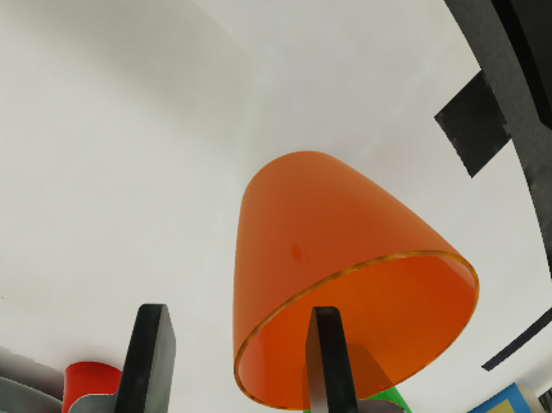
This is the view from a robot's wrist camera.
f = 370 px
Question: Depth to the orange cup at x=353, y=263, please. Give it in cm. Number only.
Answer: 7.9

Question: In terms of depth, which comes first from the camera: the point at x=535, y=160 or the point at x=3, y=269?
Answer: point at x=3, y=269

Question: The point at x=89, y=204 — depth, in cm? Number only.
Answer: 14.2

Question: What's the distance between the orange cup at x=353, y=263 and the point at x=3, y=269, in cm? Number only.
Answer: 16.9

